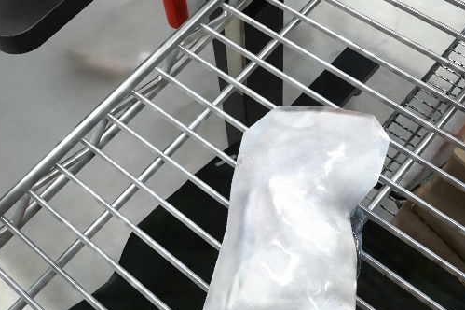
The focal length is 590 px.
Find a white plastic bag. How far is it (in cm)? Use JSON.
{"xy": [271, 260], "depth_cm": 23.1}
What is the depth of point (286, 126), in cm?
28.5
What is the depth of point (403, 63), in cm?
115.6
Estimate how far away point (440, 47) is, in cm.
116.2
